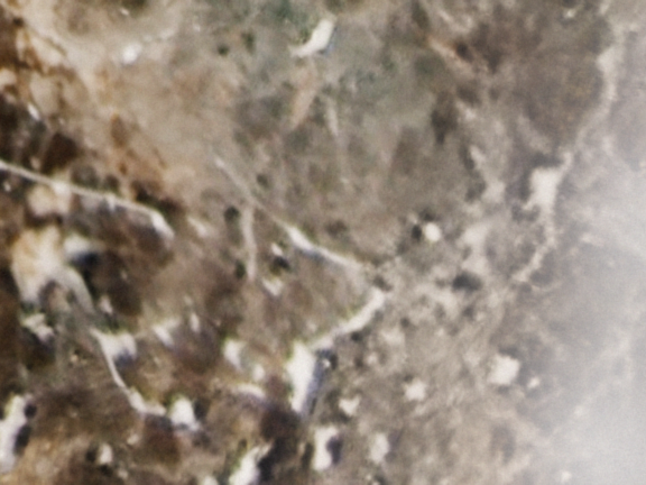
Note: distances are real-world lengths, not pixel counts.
- how far between the spot at <417, 231> and the spot at <601, 384>
- 51 millimetres
- Please report the distance between the lens and the spot at <417, 231>.
- 187 millimetres
- Measure the spot at <636, 285> to the spot at <265, 198>, straight line.
- 83 millimetres
- Judge whether the spot at <417, 76> lies more than 120 millimetres away from the camera. Return a boolean.
- true
